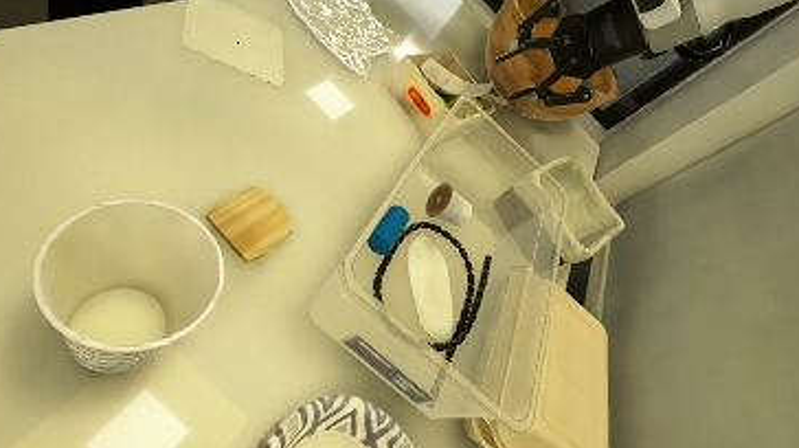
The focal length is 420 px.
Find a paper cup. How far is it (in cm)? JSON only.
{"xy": [141, 304], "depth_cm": 31.6}
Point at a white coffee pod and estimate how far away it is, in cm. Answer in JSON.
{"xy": [451, 205], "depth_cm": 53.2}
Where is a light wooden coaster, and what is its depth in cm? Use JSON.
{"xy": [260, 218], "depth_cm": 40.9}
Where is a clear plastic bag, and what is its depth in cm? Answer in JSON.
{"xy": [343, 34], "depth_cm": 62.2}
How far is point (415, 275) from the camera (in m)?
0.489
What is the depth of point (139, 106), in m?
0.407
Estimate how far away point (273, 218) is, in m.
0.417
